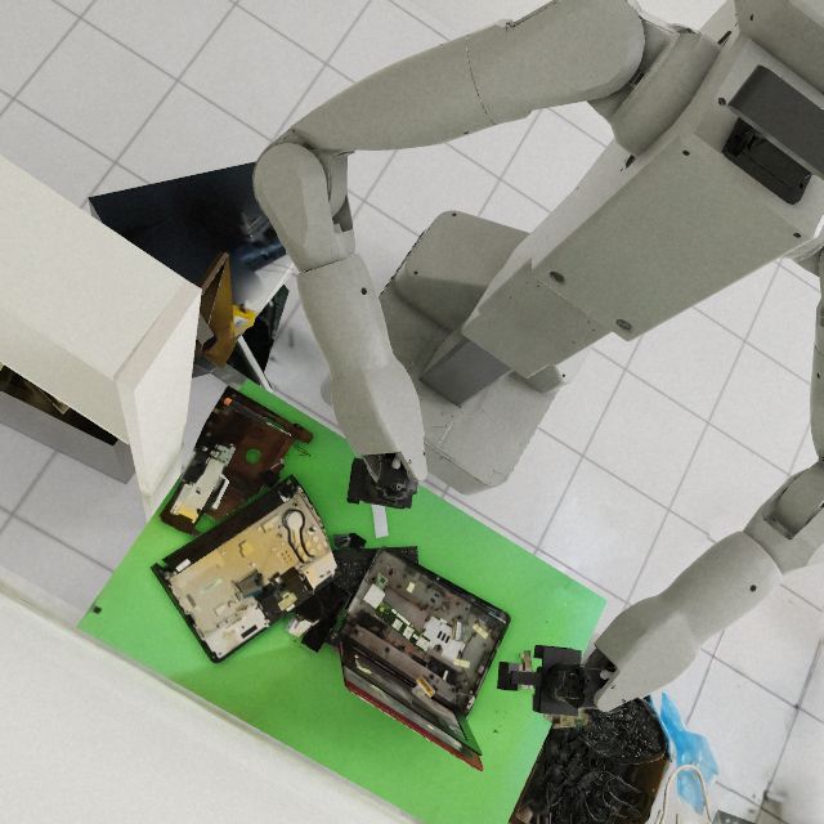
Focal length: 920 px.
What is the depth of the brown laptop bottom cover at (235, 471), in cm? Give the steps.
Physical size ~ 20.9 cm
Edges: (210, 518), (270, 410)
Size in the image = sqrt((270 - 210)**2 + (518 - 410)**2) = 124 px
Distance from the camera = focal length * physical size / size in the image = 920 * 20.9 / 124 = 155.1 cm
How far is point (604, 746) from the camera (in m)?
2.085
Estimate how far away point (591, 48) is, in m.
1.048
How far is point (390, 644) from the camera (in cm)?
156.5
